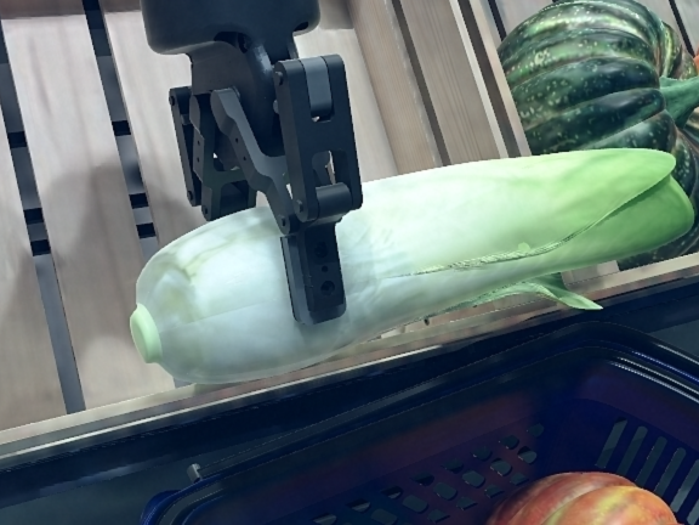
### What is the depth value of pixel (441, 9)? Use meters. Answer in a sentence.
I'd estimate 0.603 m.

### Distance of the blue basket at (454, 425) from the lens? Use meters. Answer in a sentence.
I'd say 0.609 m.

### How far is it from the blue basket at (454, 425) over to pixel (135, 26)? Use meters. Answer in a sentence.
I get 0.385 m.

